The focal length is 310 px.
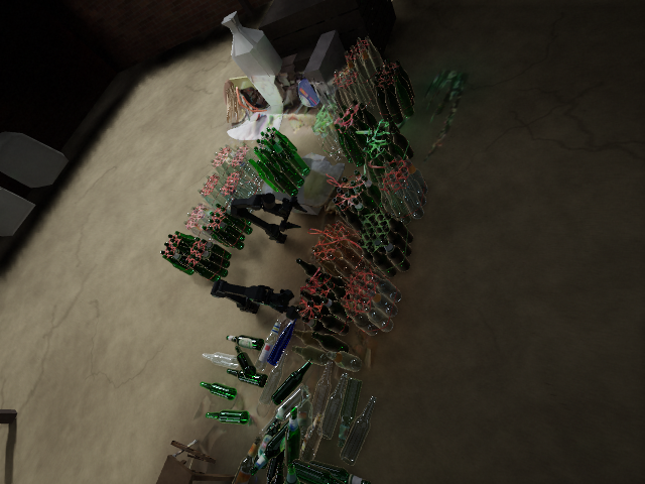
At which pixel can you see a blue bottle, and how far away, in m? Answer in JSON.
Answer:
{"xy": [279, 345], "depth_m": 1.587}

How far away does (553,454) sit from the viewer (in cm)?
99.2

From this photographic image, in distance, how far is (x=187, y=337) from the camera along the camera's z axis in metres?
2.012

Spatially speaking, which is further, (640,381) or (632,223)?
(632,223)

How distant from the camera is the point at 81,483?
1885 mm

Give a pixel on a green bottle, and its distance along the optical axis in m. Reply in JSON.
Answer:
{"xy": [243, 358], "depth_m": 1.612}

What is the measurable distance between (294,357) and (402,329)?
0.568m

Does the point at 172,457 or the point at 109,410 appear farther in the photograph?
the point at 109,410

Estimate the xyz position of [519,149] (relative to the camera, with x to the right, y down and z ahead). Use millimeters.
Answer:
(952, -445, 1509)

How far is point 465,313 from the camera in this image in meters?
1.299

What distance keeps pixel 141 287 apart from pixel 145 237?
1.820 feet

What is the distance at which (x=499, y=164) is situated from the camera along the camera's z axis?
4.998 feet

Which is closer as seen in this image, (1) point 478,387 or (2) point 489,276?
(1) point 478,387

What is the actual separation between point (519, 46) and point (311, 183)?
1424 millimetres

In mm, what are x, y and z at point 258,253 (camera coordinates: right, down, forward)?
(-420, 76, 2050)

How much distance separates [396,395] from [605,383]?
2.261 ft

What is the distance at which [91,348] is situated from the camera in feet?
8.116

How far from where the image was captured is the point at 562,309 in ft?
3.767

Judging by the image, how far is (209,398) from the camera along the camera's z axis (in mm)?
1718
